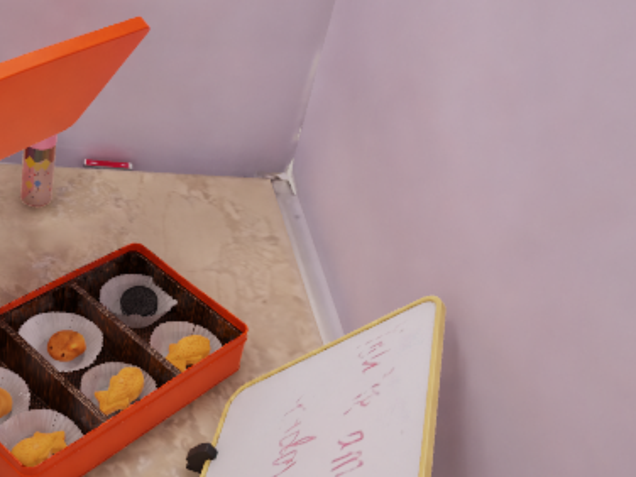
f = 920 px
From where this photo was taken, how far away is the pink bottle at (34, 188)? 121.7 cm
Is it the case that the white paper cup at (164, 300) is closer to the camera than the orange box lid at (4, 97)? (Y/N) N
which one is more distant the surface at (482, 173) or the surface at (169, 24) the surface at (169, 24)
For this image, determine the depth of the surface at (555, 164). 75.8 cm
